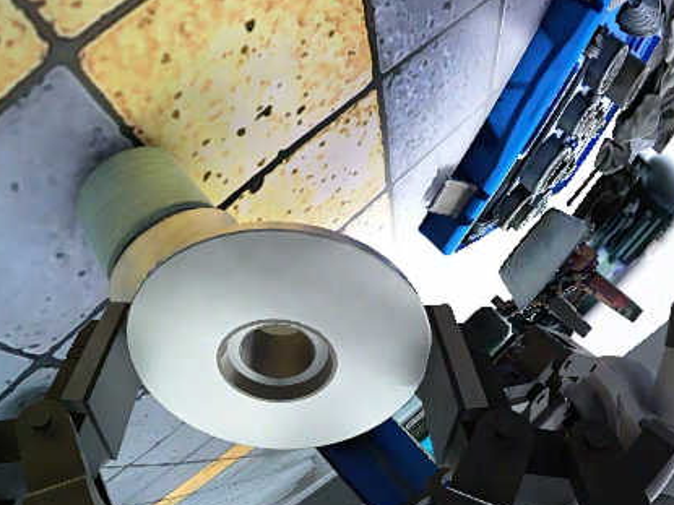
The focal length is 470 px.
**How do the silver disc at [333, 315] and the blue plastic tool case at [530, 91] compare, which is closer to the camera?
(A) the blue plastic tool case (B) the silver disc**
B

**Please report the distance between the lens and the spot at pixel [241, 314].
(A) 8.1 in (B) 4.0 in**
B

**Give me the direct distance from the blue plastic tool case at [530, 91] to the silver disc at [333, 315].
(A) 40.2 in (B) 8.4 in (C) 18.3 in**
C

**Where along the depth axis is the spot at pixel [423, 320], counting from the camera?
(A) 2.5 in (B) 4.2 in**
B

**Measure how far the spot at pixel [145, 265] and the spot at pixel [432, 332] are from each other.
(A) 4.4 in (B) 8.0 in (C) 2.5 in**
A

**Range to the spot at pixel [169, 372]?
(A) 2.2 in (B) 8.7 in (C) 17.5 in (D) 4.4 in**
D

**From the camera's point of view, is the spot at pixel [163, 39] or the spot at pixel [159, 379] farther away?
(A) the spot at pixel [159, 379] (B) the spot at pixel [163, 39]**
B

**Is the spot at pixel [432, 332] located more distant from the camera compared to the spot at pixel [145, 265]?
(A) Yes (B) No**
B

